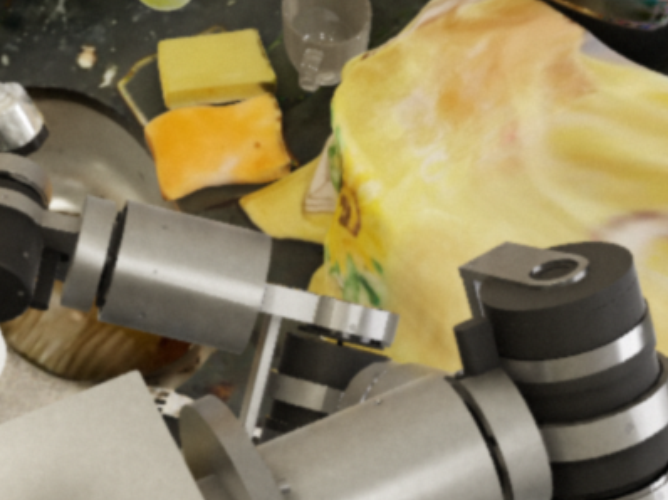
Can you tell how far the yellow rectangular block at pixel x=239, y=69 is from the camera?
That's 6.5 ft.
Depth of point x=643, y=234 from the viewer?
Estimated at 6.0 ft.
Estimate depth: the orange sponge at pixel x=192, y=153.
About 6.4 ft from the camera.
